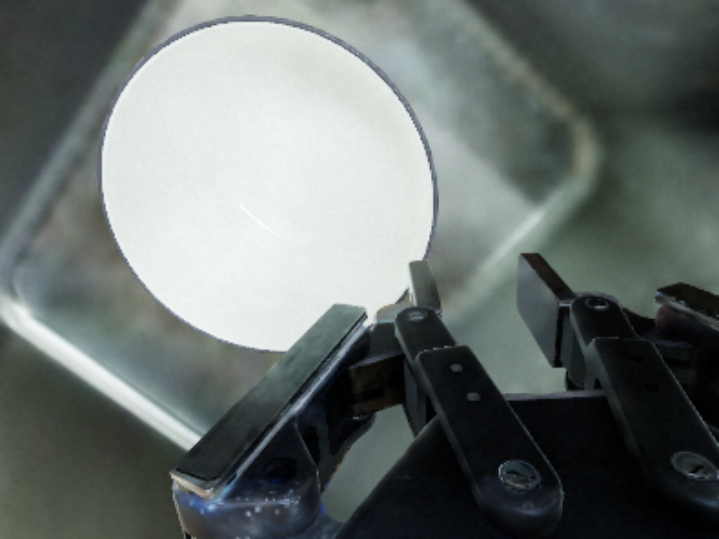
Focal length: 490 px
Compared with the white bowl at 202,206, is pixel 703,432 closer to the camera? Reply YES or NO.
Answer: YES.
How far does pixel 15,44 lie from the point of view of this shot?
Answer: The depth is 8.3 in.
From the white bowl at 202,206, how far is pixel 703,432?
Answer: Straight line: 9.9 in.
What's the 3D distance pixel 141,275 to pixel 516,213?
Answer: Best guess: 8.6 in.
Range to pixel 377,474?
Answer: Pixel 377,474 sits about 11.3 in away.
Is pixel 284,505 less than 2 in out from the lens? Reply YES or NO.
Answer: NO.
Is pixel 141,275 more than 3.9 in from where the picture was taken? Reply YES or NO.
Answer: YES.
